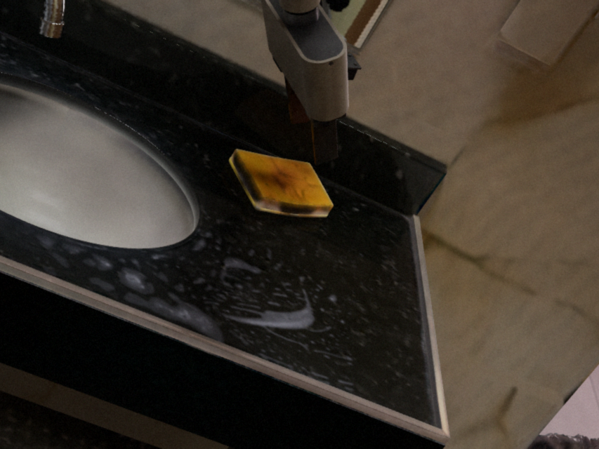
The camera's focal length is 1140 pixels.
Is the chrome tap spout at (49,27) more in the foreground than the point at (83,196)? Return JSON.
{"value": true}
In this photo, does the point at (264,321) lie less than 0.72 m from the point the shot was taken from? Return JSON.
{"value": false}
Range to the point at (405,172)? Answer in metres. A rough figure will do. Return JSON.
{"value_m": 1.40}
